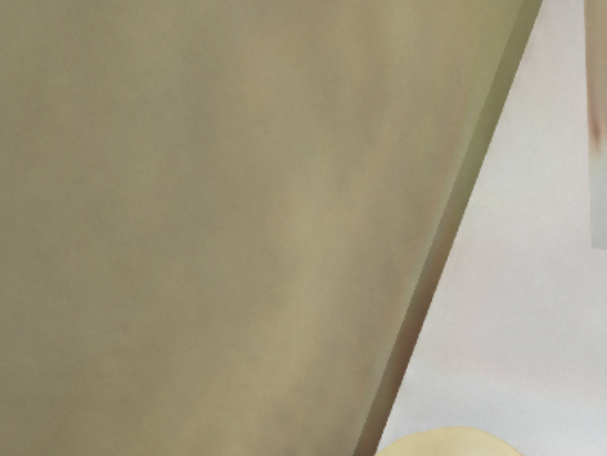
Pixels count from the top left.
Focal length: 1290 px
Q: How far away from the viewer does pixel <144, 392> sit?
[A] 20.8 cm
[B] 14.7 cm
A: B
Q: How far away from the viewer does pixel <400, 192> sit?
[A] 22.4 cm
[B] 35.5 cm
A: A
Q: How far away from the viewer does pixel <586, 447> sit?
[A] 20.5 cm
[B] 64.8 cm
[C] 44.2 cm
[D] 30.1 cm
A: A
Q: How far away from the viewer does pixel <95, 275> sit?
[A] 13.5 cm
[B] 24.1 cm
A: A
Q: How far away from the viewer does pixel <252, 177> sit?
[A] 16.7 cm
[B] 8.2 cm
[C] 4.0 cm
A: A
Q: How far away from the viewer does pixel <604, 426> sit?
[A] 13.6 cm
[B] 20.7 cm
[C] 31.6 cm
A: B
